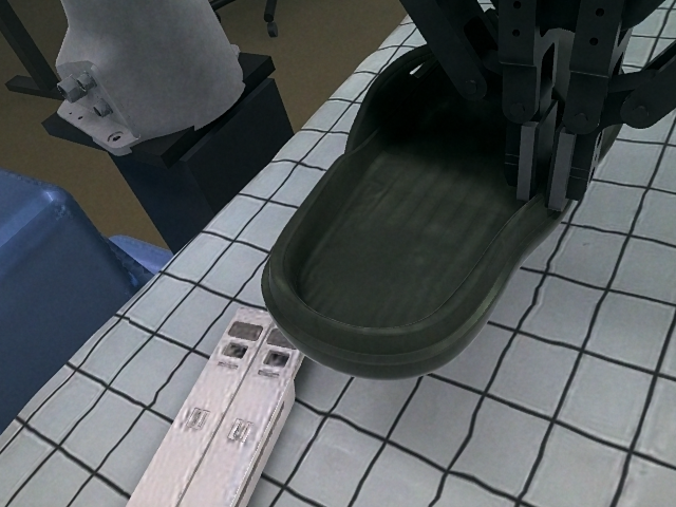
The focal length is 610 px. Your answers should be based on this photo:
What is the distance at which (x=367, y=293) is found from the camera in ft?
0.747

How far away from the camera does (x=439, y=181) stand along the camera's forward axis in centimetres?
28.1

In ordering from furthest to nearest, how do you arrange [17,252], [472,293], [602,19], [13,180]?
[13,180] → [17,252] → [472,293] → [602,19]

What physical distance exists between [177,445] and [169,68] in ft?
1.156

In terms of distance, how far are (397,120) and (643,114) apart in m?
0.139

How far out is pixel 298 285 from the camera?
23.3 centimetres

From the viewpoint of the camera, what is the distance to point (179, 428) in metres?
0.348

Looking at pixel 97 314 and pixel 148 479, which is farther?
pixel 97 314

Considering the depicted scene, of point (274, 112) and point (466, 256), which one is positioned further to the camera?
point (274, 112)

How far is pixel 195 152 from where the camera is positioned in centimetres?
58.0

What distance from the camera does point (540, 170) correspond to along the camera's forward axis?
242 millimetres

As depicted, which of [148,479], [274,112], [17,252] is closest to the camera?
[148,479]

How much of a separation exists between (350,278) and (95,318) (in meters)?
0.448

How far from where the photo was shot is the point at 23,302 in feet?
1.762

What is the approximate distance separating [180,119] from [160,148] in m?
0.034

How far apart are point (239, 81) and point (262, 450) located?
0.399 metres

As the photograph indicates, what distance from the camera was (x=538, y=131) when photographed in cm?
22.4

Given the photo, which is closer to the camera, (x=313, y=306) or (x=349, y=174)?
(x=313, y=306)

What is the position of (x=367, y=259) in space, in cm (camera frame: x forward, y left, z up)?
(24.2, -1.2, -0.2)

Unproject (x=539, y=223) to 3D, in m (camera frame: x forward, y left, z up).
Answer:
(0.245, -0.081, 0.012)

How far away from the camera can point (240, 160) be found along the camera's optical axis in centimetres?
63.1

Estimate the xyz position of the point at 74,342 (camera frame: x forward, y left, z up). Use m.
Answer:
(0.591, 0.256, -0.087)

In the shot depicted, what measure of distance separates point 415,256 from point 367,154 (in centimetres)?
7.1
